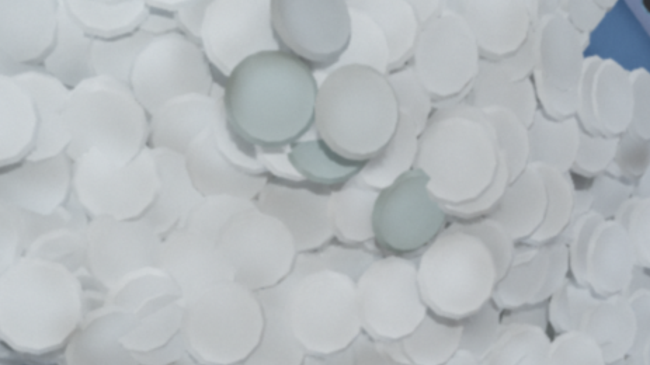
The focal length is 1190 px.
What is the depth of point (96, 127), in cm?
19.9
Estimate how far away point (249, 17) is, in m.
0.195
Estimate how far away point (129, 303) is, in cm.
20.1
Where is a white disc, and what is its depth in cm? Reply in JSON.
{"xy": [208, 336], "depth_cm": 20.6}
